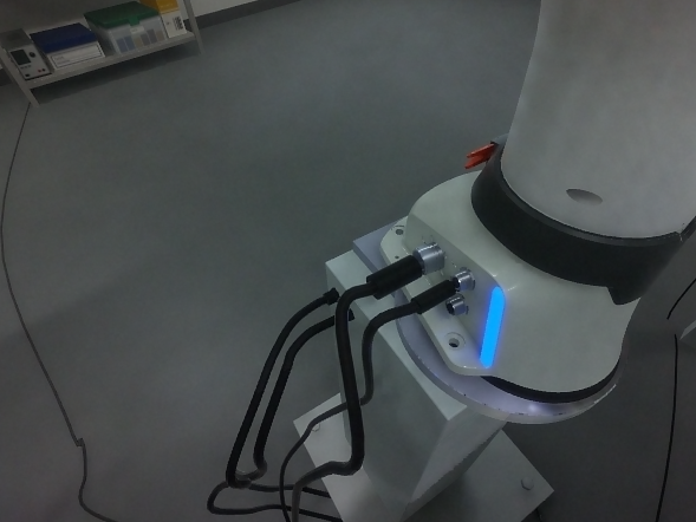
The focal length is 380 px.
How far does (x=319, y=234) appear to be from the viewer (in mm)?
1334

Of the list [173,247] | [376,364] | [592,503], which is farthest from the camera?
[173,247]

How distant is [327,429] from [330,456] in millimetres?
58

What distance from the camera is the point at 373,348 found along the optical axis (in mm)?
390

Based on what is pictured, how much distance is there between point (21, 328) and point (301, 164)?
1.09 m

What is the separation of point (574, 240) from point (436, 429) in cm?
20.7

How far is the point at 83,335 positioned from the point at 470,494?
42.90 inches

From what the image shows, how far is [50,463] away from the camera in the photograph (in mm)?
866

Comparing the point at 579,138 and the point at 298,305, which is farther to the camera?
the point at 298,305

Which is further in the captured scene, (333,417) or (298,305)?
(298,305)

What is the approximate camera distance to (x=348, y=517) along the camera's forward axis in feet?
2.50

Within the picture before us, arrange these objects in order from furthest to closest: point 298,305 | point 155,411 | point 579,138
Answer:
point 298,305 > point 155,411 > point 579,138

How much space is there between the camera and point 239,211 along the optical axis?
142.7 centimetres

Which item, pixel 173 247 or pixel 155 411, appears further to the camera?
pixel 173 247

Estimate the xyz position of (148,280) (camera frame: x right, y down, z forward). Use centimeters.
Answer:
(-64.0, 6.2, 121.8)

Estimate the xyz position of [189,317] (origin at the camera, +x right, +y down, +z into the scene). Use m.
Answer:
(-0.467, 0.165, 1.119)

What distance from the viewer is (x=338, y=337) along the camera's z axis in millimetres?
294

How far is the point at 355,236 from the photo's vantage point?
1321mm

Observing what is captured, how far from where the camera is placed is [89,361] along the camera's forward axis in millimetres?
1032

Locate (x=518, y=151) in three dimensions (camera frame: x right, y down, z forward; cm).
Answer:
(9.6, -6.2, 21.3)

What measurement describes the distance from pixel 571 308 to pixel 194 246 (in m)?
1.27

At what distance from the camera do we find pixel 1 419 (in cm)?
93.6

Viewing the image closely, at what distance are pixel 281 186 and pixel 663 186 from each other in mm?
1440
